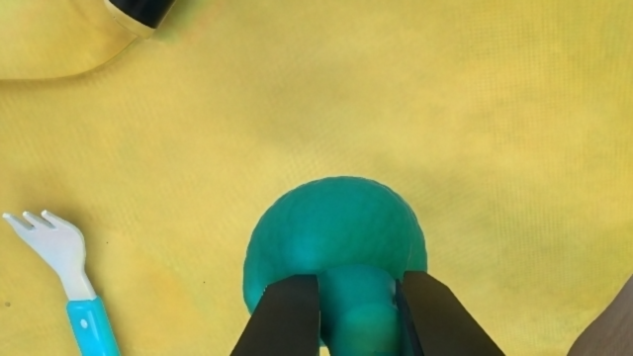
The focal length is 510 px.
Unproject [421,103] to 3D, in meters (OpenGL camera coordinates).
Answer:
(0.036, 0.026, -0.174)

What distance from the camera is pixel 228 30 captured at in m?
0.166

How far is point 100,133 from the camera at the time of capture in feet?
0.599

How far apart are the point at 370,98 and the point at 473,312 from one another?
101 mm

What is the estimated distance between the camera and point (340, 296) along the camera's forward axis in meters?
0.104

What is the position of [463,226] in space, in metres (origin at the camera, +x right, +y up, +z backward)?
(0.056, -0.019, -0.193)

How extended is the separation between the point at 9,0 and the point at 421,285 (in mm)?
152

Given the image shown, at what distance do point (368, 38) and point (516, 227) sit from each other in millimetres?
91

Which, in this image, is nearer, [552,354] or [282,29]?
[282,29]

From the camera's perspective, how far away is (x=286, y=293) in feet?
0.331

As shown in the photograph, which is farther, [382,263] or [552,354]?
[552,354]

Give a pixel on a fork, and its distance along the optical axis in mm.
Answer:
(71, 252), 194 mm

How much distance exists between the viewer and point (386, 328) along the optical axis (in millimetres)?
98

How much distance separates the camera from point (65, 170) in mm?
189

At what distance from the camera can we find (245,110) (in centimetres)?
17.7

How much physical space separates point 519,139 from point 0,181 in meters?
0.191

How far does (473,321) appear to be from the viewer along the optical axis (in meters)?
0.091
